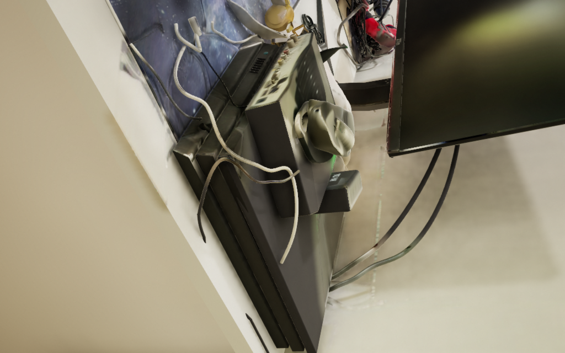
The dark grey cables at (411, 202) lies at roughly 0.805 m from the camera.
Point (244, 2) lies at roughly 0.803 m from the camera.
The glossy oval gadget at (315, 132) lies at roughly 0.630 m from the camera.
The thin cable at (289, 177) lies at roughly 0.607 m from the camera.
